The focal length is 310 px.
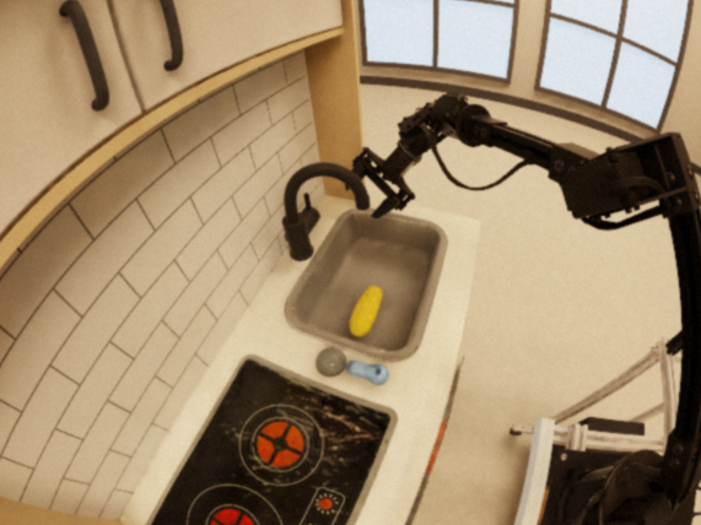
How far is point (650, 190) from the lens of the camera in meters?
0.117

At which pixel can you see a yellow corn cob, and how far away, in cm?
(357, 324), 40.2 cm

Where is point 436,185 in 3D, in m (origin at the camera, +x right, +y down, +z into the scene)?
(0.487, -0.431, 1.668)

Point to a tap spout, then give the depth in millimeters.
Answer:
[350,182], 348 millimeters

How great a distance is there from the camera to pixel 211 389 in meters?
0.319

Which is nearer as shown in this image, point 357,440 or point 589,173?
point 589,173

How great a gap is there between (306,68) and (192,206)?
0.846 feet

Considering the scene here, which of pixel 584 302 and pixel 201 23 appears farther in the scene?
pixel 584 302

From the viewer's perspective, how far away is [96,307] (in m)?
0.184

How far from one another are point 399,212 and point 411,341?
0.232 m

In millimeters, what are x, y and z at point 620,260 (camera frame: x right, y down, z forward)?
(1438, 3, 1208)

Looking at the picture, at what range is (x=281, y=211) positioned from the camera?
1.384ft

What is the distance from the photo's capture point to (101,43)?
90 millimetres

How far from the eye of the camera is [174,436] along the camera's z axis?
0.911ft

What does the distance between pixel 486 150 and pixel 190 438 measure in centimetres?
223.3

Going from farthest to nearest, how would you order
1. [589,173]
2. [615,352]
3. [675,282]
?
[675,282]
[615,352]
[589,173]

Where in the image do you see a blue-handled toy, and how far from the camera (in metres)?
(333,364), 0.320 metres

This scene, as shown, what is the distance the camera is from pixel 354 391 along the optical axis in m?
0.314

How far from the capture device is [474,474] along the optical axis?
2.432ft

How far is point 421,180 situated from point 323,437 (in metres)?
1.626
